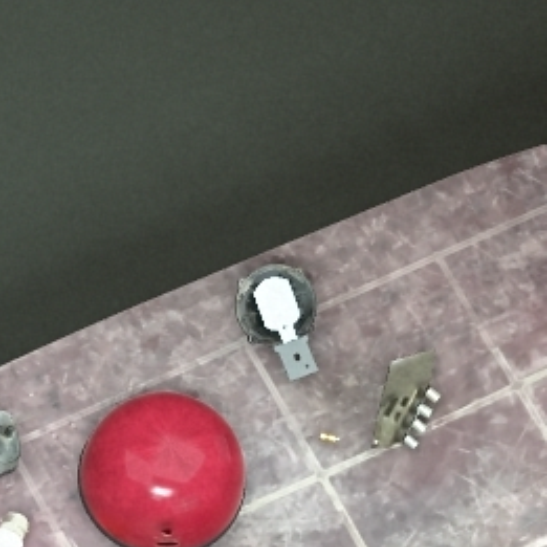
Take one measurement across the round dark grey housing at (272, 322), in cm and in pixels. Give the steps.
Real size ≈ 7.3 cm
Edges: (239, 323), (314, 321)
Apparent size = √((314 - 239)² + (323 - 321)²) = 75 px
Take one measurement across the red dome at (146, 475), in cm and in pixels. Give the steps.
Real size ≈ 15.8 cm
Edges: (77, 475), (244, 475)
Apparent size = 244 - 77 = 167 px
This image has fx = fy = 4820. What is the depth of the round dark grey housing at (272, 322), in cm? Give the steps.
Depth = focal length · real size / apparent size = 4820 · 7.3 / 75 = 469.1 cm
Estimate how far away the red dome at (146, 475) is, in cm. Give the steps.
Depth = focal length · real size / apparent size = 4820 · 15.8 / 167 = 456.0 cm
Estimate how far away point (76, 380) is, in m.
4.620
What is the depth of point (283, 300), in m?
4.620
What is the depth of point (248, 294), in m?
4.639
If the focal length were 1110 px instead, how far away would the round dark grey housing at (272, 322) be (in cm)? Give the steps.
Depth = focal length · real size / apparent size = 1110 · 7.3 / 75 = 108.0 cm
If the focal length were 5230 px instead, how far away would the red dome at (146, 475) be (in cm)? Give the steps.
Depth = focal length · real size / apparent size = 5230 · 15.8 / 167 = 494.8 cm
